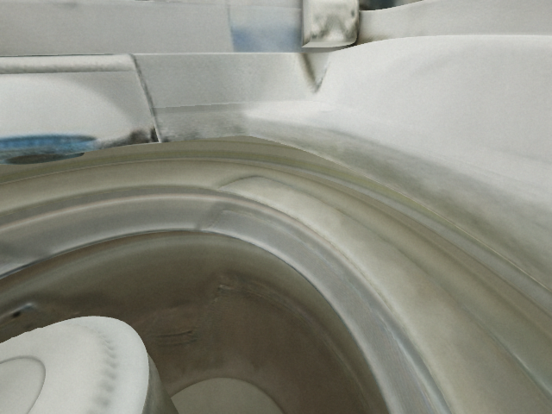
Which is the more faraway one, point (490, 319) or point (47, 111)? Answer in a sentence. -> It would be point (47, 111).
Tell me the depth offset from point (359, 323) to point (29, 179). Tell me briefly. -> Around 64 mm deeper.
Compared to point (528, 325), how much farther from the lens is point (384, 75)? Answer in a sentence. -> Point (384, 75) is farther by 29 mm.
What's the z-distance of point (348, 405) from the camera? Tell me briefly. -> Roughly 243 mm.
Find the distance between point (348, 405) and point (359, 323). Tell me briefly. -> Estimated: 177 mm.
